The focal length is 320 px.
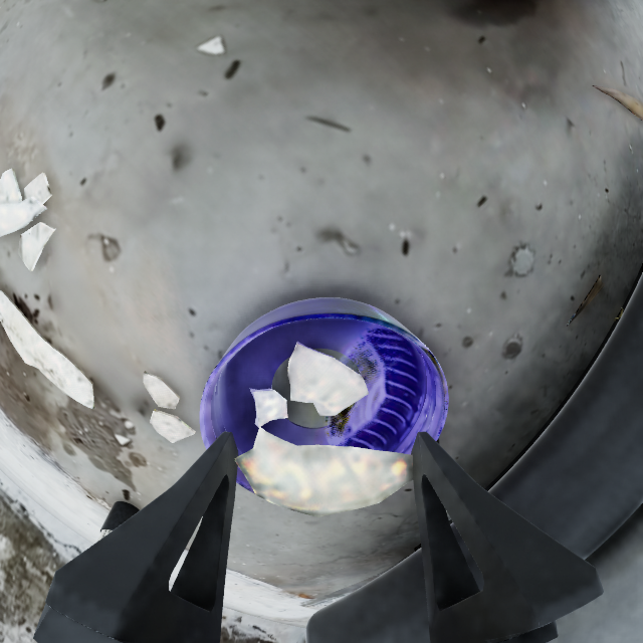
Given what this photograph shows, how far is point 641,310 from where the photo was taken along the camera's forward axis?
0.09m

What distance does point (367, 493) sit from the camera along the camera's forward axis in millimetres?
101

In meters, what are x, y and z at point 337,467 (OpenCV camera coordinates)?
(0.005, 0.051, 0.102)

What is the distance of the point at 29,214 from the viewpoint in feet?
0.35

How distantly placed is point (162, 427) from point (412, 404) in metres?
0.14

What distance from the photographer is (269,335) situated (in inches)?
5.55

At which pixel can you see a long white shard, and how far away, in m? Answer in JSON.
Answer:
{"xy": [44, 351], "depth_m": 0.134}

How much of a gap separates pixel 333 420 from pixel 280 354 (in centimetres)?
4.7

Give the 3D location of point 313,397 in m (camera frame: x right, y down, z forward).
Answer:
(-0.004, 0.036, 0.149)

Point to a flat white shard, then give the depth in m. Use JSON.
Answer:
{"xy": [26, 248], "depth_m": 0.115}

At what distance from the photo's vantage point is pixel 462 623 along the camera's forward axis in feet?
0.16

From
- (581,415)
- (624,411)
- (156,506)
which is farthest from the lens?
(581,415)

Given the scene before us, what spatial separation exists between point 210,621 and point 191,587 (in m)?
0.01

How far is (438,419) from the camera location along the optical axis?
0.13 metres

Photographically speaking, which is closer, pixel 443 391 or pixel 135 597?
pixel 135 597

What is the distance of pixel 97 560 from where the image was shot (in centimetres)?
3.9

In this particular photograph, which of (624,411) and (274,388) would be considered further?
(274,388)

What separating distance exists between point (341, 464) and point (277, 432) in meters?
0.06

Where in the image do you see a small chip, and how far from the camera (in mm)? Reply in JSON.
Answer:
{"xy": [270, 407], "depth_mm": 144}

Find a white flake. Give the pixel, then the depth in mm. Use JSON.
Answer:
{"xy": [177, 432], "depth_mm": 158}

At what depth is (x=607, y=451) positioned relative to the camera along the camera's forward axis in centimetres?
8.5
